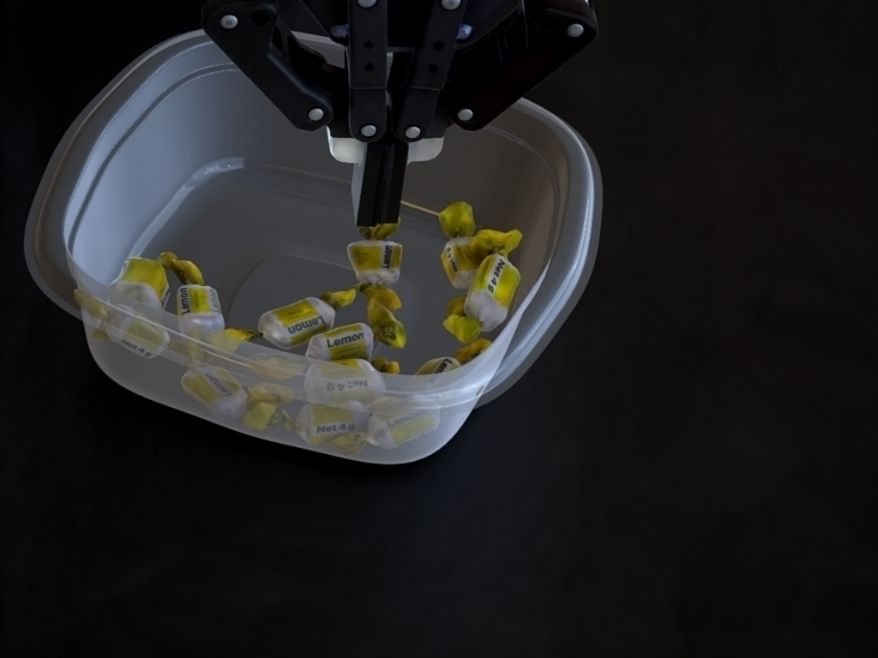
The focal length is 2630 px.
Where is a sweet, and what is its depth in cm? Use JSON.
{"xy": [381, 269], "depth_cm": 90.1}
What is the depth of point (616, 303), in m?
0.917
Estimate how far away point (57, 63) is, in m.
0.981
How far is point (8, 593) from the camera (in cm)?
79.6
